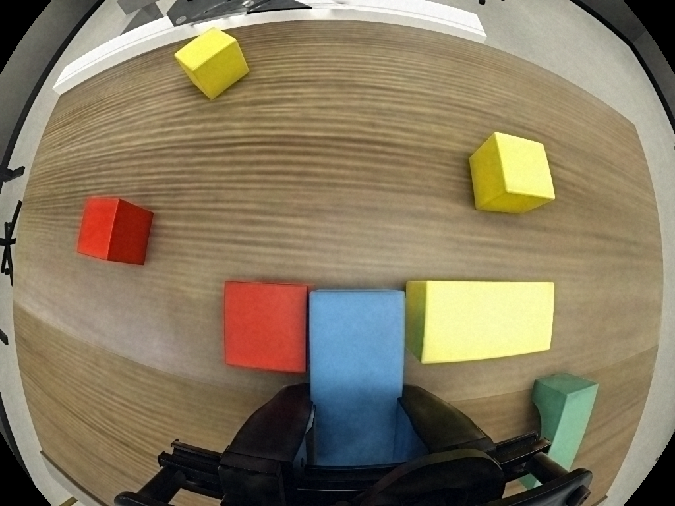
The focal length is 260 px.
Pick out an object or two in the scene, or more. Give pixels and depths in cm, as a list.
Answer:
- yellow cube (498, 164): 9.0 cm
- green bridge block (567, 427): 7.2 cm
- red cube (261, 338): 8.0 cm
- blue rectangular block (349, 339): 7.3 cm
- yellow rectangular block (499, 308): 8.0 cm

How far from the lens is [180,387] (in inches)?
4.11

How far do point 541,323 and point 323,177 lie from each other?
0.368ft

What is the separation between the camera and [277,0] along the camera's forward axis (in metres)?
0.144

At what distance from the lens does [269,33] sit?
0.129 m

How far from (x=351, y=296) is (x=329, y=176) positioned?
0.206 ft

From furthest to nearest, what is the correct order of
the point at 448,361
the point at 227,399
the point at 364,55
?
the point at 364,55 > the point at 227,399 > the point at 448,361

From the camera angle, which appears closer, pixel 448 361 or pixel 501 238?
pixel 448 361

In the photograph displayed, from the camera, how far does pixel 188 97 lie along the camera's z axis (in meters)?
0.124

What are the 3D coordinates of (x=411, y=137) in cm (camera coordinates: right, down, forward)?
(3.7, -5.7, 11.8)

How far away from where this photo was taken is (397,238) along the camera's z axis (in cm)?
11.2

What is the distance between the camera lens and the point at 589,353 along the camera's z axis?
0.102m

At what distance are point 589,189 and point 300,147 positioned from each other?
0.186m

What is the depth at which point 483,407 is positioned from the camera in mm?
102

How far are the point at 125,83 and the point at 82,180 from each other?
84mm

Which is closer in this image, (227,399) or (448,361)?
(448,361)

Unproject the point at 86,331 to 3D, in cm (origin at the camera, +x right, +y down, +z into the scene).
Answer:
(-15.9, 5.0, 10.7)

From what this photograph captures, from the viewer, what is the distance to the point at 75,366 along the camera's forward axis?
0.104 m
